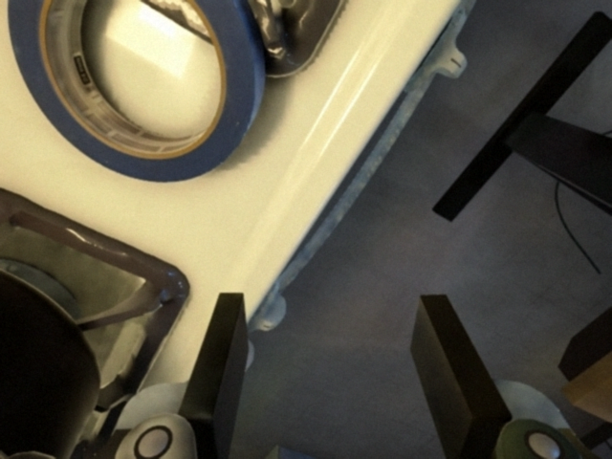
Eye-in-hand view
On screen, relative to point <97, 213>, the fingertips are lower.
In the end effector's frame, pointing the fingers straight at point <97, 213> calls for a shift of 139mm left and 24mm down.
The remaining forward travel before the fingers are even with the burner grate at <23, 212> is 115mm.
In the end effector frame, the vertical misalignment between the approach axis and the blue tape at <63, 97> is 49mm up.
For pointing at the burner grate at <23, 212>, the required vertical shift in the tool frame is down.
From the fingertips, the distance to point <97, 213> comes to 188mm.
